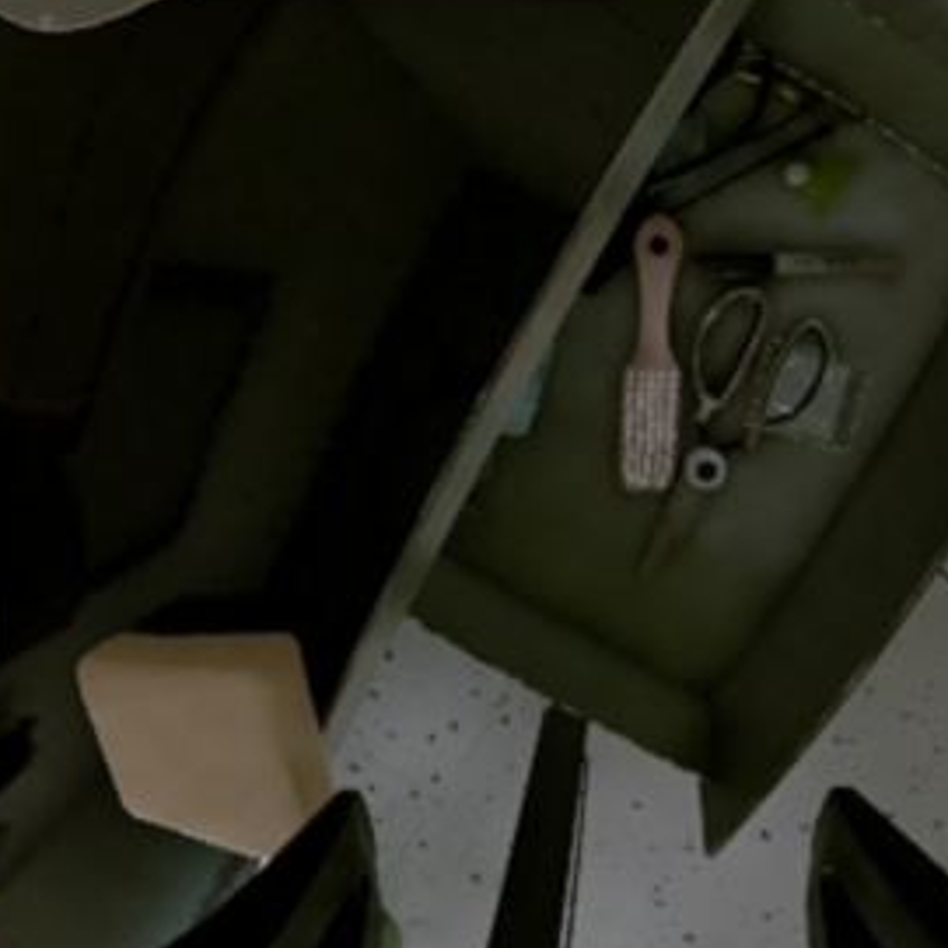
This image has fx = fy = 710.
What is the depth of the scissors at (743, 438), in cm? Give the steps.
True size ≈ 17.5 cm
Edges: (643, 563), (828, 334)
Apparent size = √((828 − 643)² + (563 − 334)²) = 294 px
Depth = focal length × true size ÷ apparent size = 710 × 17.5 ÷ 294 = 42.3 cm
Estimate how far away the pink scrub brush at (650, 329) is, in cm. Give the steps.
True size ≈ 15.7 cm
Edges: (650, 221), (650, 493)
Apparent size = 493 − 221 = 272 px
Depth = focal length × true size ÷ apparent size = 710 × 15.7 ÷ 272 = 41.0 cm
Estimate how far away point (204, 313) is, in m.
0.119
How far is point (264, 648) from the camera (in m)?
0.121
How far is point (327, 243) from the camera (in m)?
0.115
